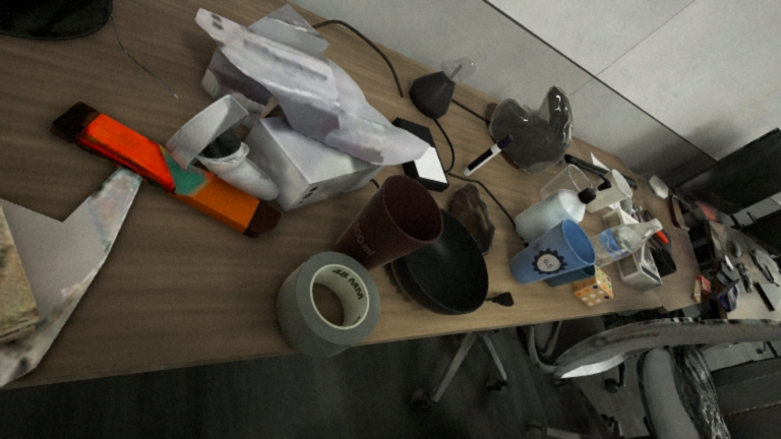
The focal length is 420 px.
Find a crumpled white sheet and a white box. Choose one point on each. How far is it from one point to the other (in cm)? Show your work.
Crumpled white sheet: at (287, 72), depth ≈ 53.3 cm
White box: at (309, 174), depth ≈ 50.1 cm
Gap across the image ≈ 13.7 cm
Depth gap = 53.3 − 50.1 = 3.2 cm
Straight-line distance = √(gap across the image² + depth gap²) = √(13.7² + 3.2²) = 14.1 cm
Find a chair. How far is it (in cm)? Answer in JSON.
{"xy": [593, 354], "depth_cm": 95.8}
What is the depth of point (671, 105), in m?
1.468
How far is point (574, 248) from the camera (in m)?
0.769
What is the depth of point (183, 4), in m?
0.611
